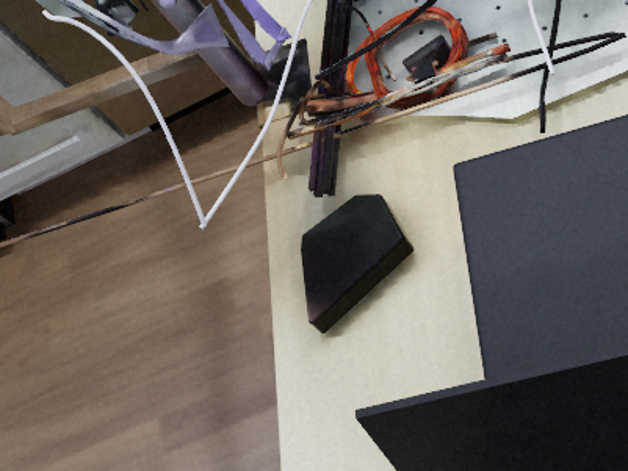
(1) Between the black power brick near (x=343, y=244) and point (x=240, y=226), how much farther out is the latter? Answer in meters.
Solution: 1.02
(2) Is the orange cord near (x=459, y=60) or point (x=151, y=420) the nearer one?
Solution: orange cord near (x=459, y=60)
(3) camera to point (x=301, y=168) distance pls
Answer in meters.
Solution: 1.28
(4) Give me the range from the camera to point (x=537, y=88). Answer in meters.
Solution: 1.19
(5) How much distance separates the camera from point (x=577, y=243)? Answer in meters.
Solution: 1.03
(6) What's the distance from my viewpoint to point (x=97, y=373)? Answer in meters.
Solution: 2.20
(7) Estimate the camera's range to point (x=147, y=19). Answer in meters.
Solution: 2.00
